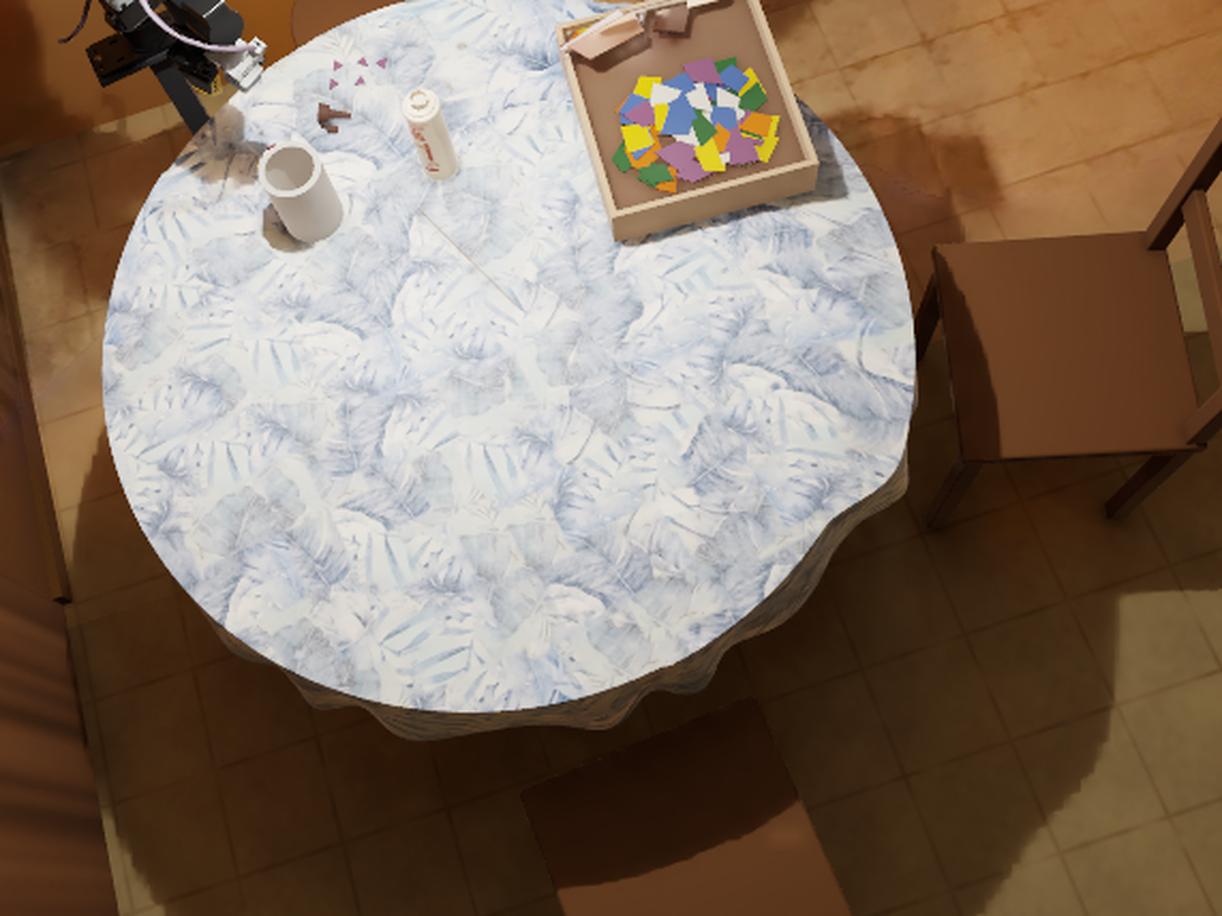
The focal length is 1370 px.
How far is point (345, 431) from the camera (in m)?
2.056
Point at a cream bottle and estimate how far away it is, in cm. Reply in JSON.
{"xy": [435, 131], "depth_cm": 206.3}
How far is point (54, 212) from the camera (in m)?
3.126
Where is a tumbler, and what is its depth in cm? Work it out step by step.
Position in the image: (283, 172)
Opposite edges: (277, 145), (324, 239)
Size in the image = √((324 - 277)² + (239 - 145)²) = 105 px
Real size ≈ 17.1 cm
Depth = focal length · real size / size in the image = 1370 · 17.1 / 105 = 223.1 cm
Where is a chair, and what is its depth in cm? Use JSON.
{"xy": [713, 844], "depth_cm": 207.4}
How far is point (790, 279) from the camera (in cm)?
207.1
